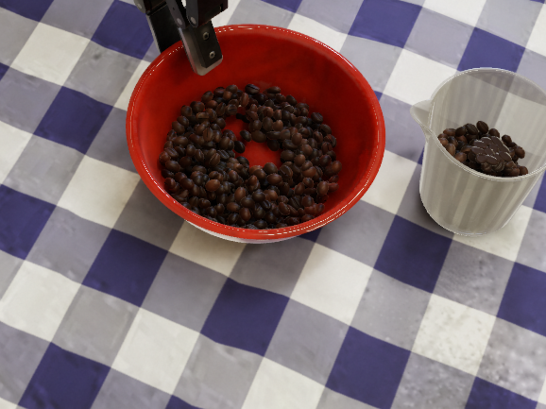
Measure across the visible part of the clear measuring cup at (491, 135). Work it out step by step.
Physical size ≈ 10.4 cm
Opposite edges: (421, 198), (545, 89)
Size in the image = √((545 - 421)² + (198 - 89)²) = 165 px
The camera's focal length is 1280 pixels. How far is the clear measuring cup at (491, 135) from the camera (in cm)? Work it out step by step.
Distance = focal length · physical size / size in the image = 1280 · 10.4 / 165 = 80.7 cm
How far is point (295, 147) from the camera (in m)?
0.840
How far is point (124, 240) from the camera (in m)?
0.815
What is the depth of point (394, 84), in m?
0.895
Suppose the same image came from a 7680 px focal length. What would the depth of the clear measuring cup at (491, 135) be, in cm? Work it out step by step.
Distance = focal length · physical size / size in the image = 7680 · 10.4 / 165 = 484.1 cm
